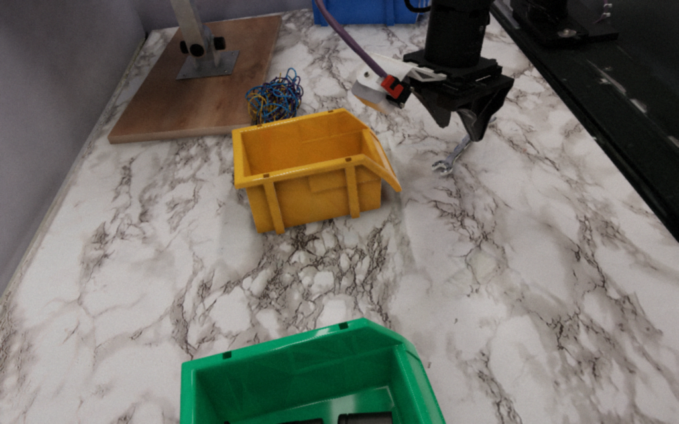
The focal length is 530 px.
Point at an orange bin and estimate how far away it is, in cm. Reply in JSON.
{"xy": [334, 171], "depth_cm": 57.0}
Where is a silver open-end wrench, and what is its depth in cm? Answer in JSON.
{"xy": [461, 146], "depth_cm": 69.0}
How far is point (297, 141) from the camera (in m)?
0.66
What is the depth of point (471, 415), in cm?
41.8
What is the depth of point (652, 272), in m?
0.51
